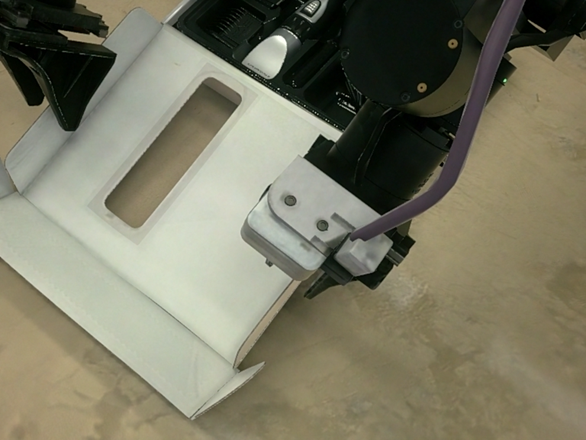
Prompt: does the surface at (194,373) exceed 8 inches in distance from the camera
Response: Yes.

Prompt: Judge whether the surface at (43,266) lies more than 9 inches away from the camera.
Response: Yes.

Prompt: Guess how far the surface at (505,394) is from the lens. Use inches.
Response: 20.0 inches.

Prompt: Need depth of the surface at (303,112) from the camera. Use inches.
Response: 22.0 inches.

